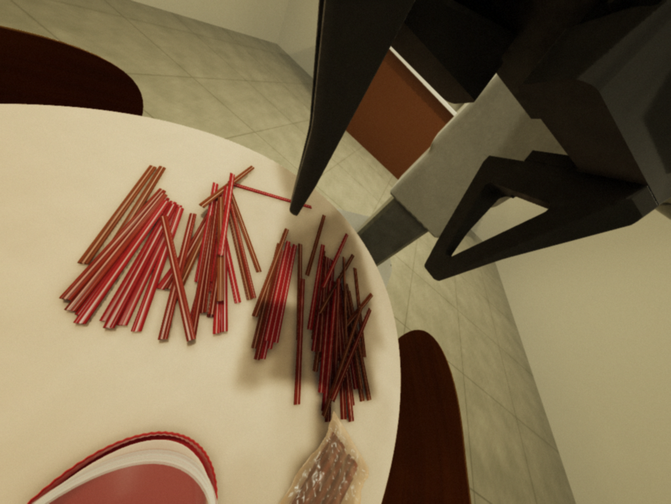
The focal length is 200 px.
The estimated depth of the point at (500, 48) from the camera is 3 inches.
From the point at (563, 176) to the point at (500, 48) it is 2 inches.
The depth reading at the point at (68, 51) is 13 inches.
